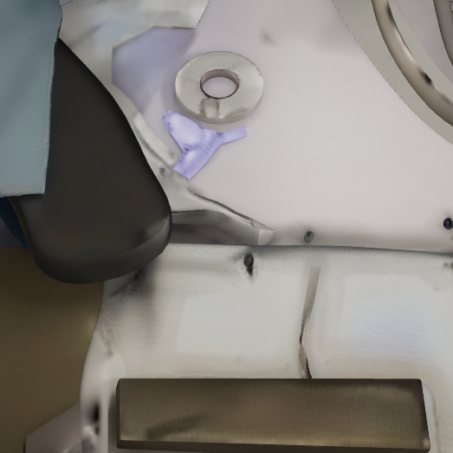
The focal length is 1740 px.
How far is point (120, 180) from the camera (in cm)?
156.7
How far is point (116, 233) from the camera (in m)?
1.53
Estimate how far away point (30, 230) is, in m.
1.54
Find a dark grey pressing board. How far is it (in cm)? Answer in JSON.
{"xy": [109, 237], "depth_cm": 152.5}
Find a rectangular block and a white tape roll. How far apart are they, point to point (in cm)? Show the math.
Rectangular block: at (197, 406), depth ≈ 152.4 cm
White tape roll: at (188, 100), depth ≈ 180.5 cm
Gap across the image ≈ 28.9 cm
Depth gap = 180.5 - 152.4 = 28.1 cm
Distance = √(gap across the image² + depth gap²) = √(28.9² + 28.1²) = 40.3 cm
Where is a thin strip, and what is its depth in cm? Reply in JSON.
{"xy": [306, 366], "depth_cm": 157.5}
